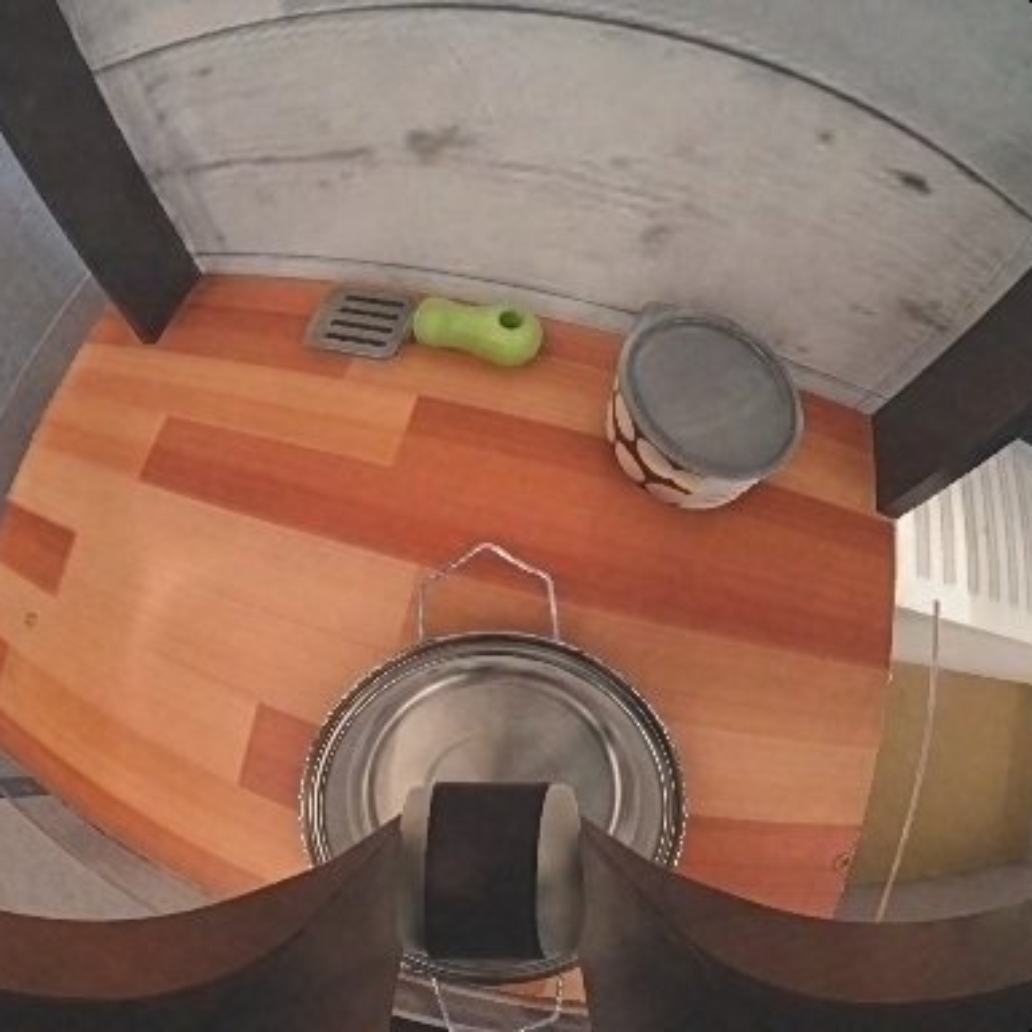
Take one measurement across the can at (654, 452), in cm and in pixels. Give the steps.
Physical size ≈ 5.0 cm
Edges: (604, 414), (722, 504)
Size in the image = sqrt((722 - 604)^2 + (504 - 414)^2) = 148 px
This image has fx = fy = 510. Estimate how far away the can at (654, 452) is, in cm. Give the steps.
Depth = focal length * physical size / size in the image = 510 * 5.0 / 148 = 17.2 cm
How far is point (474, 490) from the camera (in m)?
0.169
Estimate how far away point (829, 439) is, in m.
0.176
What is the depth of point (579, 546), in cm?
16.3
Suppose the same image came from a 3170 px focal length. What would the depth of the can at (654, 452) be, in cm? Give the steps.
Depth = focal length * physical size / size in the image = 3170 * 5.0 / 148 = 107.1 cm
